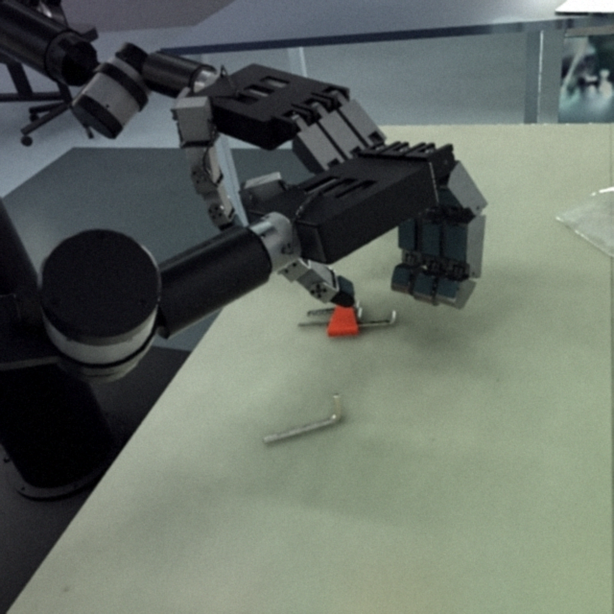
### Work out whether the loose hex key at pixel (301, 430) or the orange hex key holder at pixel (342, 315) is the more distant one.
the orange hex key holder

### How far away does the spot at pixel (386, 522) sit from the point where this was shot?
496 mm

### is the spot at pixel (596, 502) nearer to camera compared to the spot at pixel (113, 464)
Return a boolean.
true

